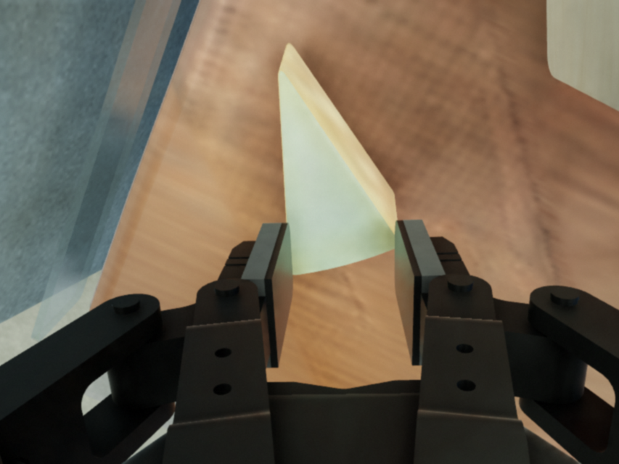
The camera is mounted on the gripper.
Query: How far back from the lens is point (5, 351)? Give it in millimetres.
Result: around 1085 millimetres
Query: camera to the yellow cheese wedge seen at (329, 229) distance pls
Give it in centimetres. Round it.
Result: around 17 centimetres
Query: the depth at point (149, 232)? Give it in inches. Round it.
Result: around 9 inches
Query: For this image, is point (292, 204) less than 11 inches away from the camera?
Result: yes
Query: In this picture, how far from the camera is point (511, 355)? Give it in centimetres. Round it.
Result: around 11 centimetres
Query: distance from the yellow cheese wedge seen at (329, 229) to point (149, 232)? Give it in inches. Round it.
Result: around 3 inches
